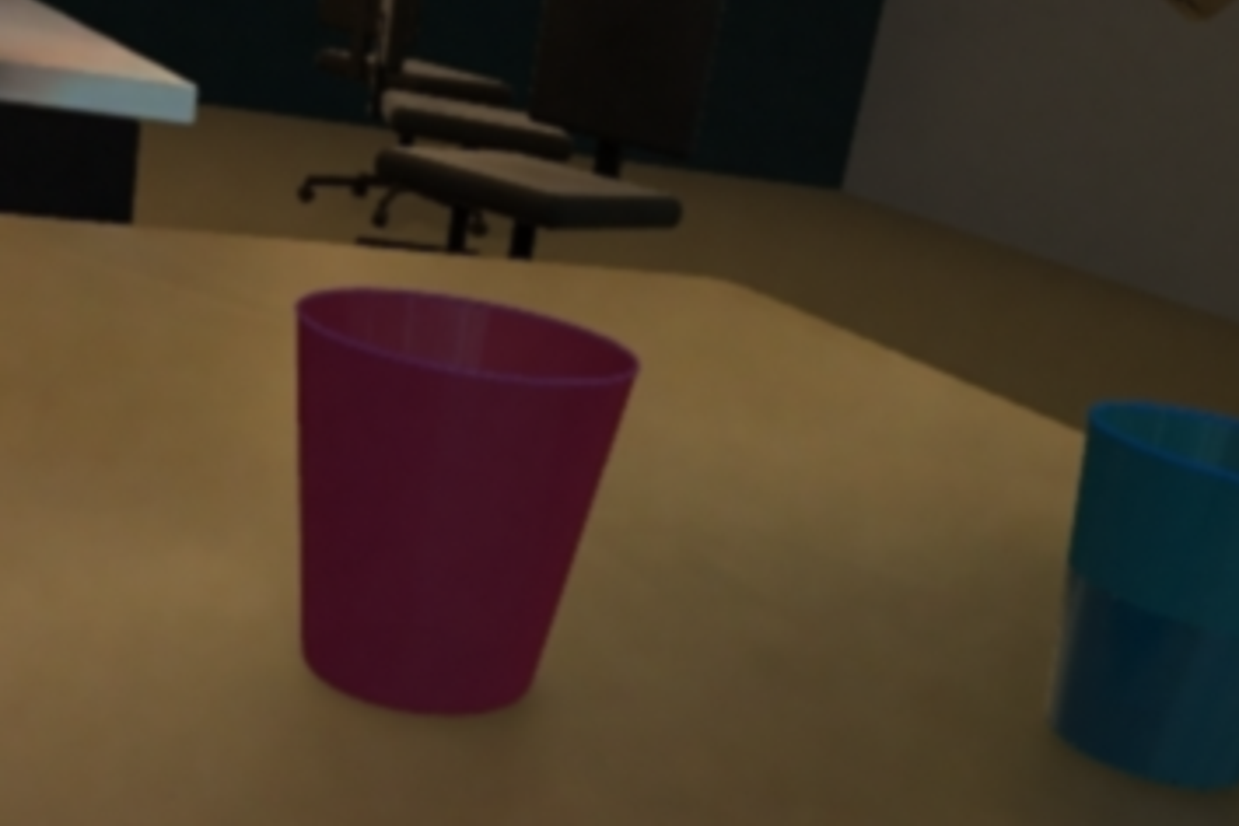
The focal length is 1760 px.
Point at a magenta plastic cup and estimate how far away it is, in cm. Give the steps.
Location: (491, 421)
Edges: (297, 481), (584, 529)
Span in pixels = √((584 - 297)² + (529 - 481)²) = 291 px
Real span ≈ 6.4 cm
Distance = focal length × real span / span in pixels = 1760 × 6.4 / 291 = 38.7 cm
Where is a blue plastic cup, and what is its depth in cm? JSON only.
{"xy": [1219, 537], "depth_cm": 40.6}
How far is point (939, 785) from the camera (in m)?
0.412
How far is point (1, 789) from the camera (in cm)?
32.7
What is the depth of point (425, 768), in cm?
36.9
